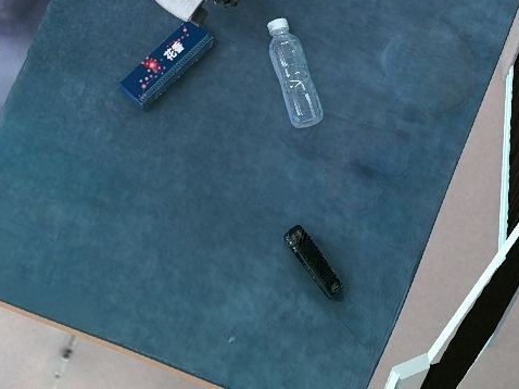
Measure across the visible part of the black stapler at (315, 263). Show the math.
Actual span ≈ 12.6 cm
Endpoints: (290, 229), (338, 293)
Span in the image = √((338 − 290)² + (293 − 229)²) = 80 px
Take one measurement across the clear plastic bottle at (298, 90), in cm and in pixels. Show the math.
Actual span ≈ 16.3 cm
Endpoints: (279, 29), (310, 125)
Span in the image = √((310 − 279)² + (125 − 29)²) = 101 px
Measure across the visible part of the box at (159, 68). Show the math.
Actual span ≈ 16.5 cm
Endpoints: (128, 98), (203, 28)
Span in the image = √((203 − 128)² + (98 − 28)²) = 103 px
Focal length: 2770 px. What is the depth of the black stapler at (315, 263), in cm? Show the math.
Distance from the camera = focal length × actual span / span in the image = 2770 × 12.6 / 80 = 436.3 cm
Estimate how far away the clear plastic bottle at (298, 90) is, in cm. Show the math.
Distance from the camera = focal length × actual span / span in the image = 2770 × 16.3 / 101 = 447.0 cm
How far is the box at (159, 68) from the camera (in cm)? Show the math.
Distance from the camera = focal length × actual span / span in the image = 2770 × 16.5 / 103 = 443.7 cm
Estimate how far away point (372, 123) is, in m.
4.441
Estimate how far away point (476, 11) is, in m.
4.505
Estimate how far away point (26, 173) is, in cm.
439.9
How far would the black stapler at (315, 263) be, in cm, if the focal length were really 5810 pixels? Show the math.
Distance from the camera = focal length × actual span / span in the image = 5810 × 12.6 / 80 = 915.1 cm
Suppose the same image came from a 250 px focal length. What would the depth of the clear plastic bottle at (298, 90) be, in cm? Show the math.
Distance from the camera = focal length × actual span / span in the image = 250 × 16.3 / 101 = 40.3 cm
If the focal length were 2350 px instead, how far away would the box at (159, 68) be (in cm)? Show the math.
Distance from the camera = focal length × actual span / span in the image = 2350 × 16.5 / 103 = 376.5 cm
